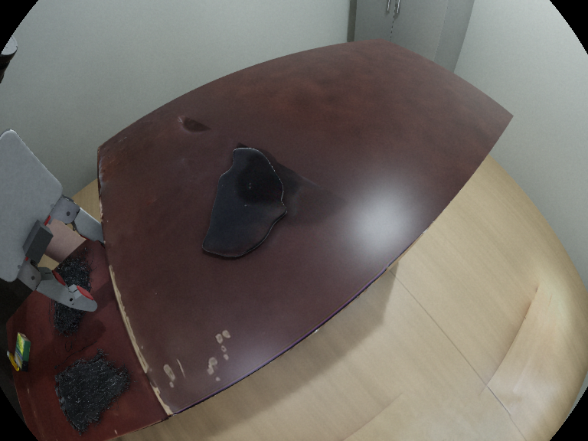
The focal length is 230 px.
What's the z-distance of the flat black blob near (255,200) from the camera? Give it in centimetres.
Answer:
22.1
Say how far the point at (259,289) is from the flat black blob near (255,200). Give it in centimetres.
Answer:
8.3
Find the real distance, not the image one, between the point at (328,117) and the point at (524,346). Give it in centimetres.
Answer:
172.8
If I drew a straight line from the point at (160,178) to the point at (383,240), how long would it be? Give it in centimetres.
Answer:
27.0
